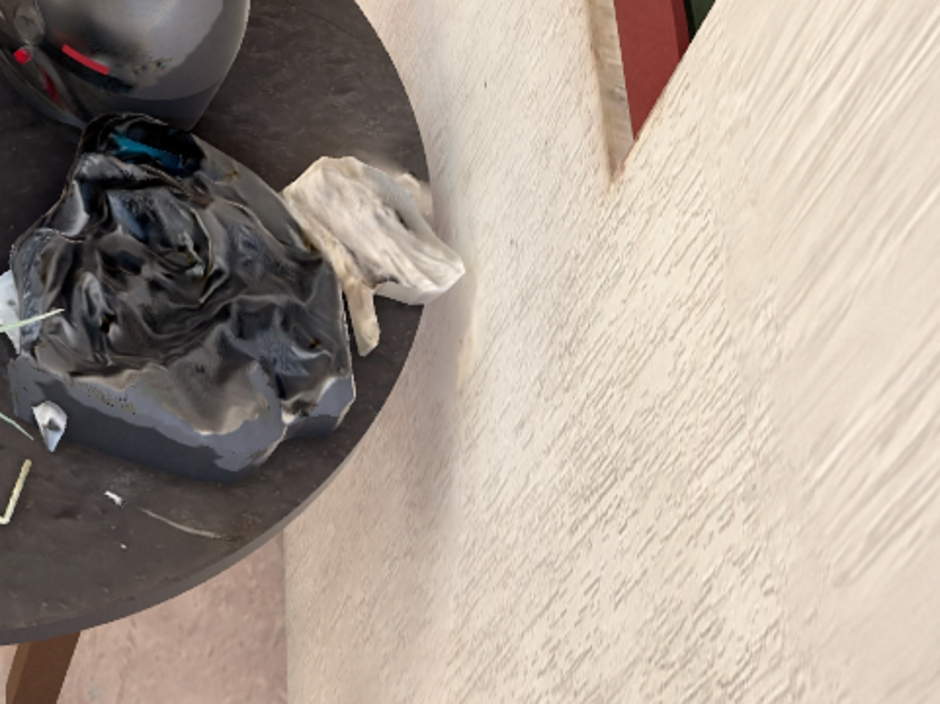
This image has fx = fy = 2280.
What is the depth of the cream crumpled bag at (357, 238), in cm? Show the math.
True span ≈ 15.7 cm
Opposite edges: (306, 172), (409, 304)
Apparent span = √((409 − 306)² + (304 − 172)²) = 167 px
Depth = focal length × true span ÷ apparent span = 2280 × 15.7 ÷ 167 = 214.3 cm
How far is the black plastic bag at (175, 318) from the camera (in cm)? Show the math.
True span ≈ 31.6 cm
Opposite edges: (28, 229), (341, 418)
Apparent span = √((341 − 28)² + (418 − 229)²) = 366 px
Depth = focal length × true span ÷ apparent span = 2280 × 31.6 ÷ 366 = 196.9 cm
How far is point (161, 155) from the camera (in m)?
2.070
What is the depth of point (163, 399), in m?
1.900
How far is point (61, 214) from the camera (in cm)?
201.2
